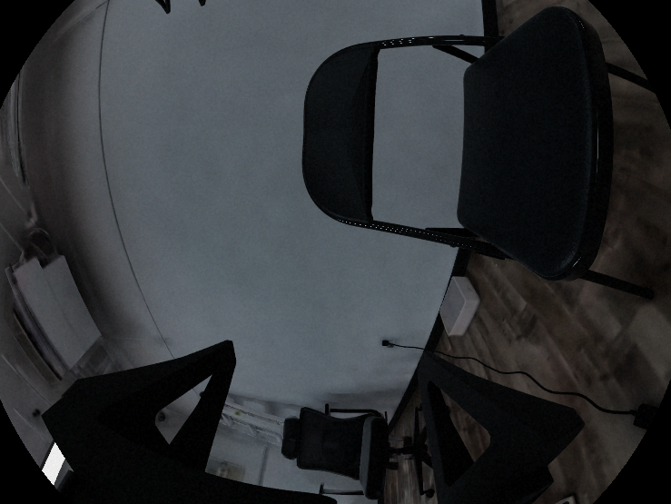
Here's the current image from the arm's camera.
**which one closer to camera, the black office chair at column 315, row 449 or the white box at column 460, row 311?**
The white box.

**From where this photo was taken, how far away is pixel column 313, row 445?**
144.3 cm.

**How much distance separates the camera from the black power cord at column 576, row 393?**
35.0 cm.

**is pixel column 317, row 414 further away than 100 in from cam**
No.

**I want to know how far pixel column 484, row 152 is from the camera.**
39.6 cm.

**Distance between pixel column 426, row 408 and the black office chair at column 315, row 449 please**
192.1 cm.

